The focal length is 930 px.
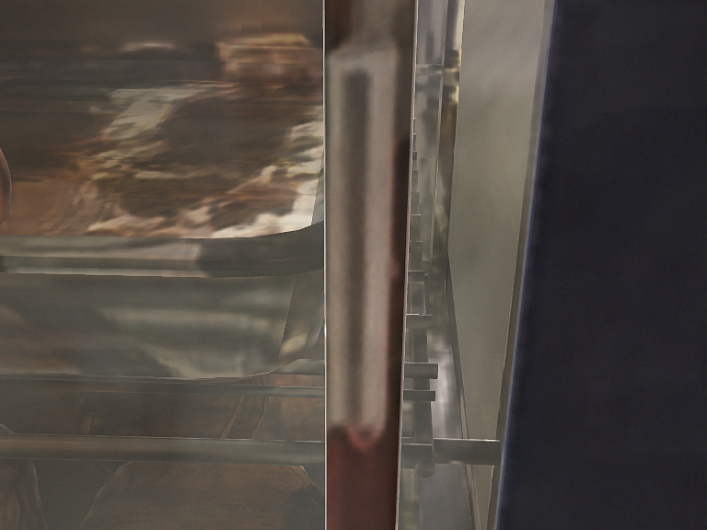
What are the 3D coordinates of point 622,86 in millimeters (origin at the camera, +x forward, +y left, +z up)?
(98, -28, 19)

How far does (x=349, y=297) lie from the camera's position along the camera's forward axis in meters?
0.11

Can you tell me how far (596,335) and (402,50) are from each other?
4.2 cm

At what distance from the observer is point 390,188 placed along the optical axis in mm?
107

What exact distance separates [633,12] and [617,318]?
0.119ft

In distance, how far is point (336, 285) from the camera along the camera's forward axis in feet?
0.37

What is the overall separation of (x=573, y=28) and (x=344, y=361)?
49 millimetres

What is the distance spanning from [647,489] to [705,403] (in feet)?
0.05

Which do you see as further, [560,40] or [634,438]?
[634,438]

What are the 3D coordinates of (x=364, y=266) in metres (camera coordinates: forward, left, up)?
(0.112, -0.001, 0.000)

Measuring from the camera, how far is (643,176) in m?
0.10

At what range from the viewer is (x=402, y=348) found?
117 millimetres

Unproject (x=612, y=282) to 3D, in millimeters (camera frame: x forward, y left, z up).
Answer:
(109, -30, -2)

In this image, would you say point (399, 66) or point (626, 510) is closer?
point (399, 66)

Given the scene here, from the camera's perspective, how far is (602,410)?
0.384 ft

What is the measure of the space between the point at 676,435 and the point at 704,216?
31 mm

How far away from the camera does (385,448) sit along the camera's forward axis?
0.12 metres

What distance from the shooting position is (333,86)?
0.337ft

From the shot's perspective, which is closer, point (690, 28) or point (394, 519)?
point (690, 28)

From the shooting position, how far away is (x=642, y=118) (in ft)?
0.33
